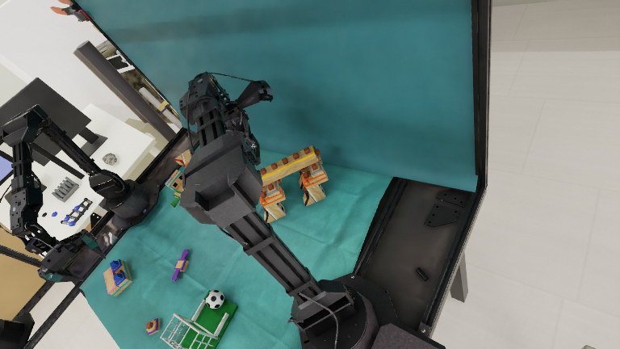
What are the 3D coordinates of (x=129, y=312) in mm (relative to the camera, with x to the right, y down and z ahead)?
(-528, 403, 925)

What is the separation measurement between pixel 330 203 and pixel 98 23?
99.0cm

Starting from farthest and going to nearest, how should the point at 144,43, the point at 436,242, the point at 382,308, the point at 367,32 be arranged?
1. the point at 144,43
2. the point at 436,242
3. the point at 382,308
4. the point at 367,32

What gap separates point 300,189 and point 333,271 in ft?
0.93

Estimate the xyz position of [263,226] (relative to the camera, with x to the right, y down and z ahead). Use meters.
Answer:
(-0.060, 0.067, 0.406)

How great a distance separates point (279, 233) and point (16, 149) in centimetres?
75.7

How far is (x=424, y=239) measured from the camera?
709 millimetres

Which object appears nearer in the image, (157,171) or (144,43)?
(144,43)

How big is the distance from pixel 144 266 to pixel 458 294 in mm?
1115

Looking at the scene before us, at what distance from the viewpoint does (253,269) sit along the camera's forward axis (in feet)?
2.76

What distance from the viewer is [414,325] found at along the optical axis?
617 mm

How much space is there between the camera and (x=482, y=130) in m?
0.57

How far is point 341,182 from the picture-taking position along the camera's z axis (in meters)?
0.90

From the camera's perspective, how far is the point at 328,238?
0.81 metres

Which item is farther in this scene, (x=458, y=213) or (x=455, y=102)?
(x=458, y=213)

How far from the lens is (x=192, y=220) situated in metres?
1.05

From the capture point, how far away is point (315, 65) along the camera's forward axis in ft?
2.24
